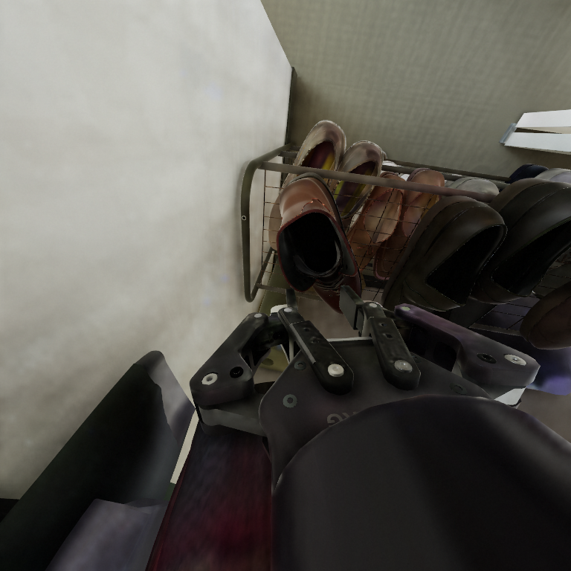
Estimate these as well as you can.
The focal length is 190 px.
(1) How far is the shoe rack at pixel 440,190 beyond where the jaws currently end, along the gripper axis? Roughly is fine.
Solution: 18 cm.
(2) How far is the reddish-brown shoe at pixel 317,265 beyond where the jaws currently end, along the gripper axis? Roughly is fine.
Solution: 21 cm.
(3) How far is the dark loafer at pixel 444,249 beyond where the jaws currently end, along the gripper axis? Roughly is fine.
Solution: 12 cm.
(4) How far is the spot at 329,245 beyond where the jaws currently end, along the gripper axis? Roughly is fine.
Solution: 20 cm.
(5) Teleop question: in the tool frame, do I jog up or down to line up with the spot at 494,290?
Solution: Down.
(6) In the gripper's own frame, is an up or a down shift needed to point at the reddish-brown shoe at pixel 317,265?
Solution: Down.
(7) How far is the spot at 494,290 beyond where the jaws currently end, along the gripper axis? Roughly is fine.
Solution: 11 cm.
